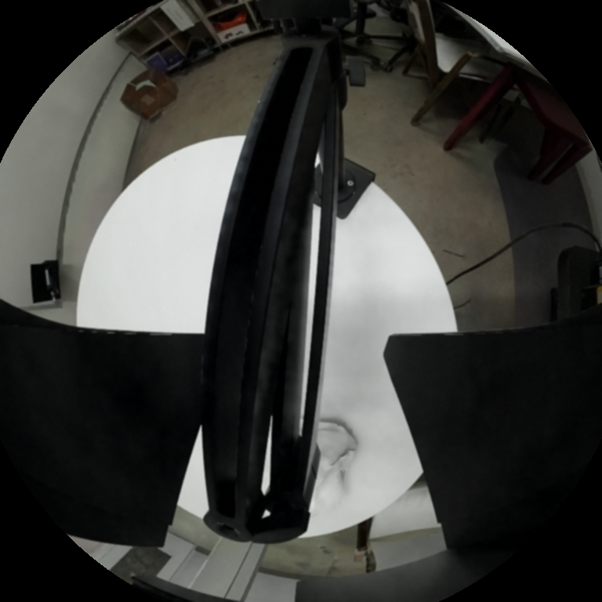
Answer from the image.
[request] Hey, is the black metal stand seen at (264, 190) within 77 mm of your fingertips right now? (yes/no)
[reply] yes
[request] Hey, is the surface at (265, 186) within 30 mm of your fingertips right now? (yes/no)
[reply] no
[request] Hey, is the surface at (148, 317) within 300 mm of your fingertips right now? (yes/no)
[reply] no
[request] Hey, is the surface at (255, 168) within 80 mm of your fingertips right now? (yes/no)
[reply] yes
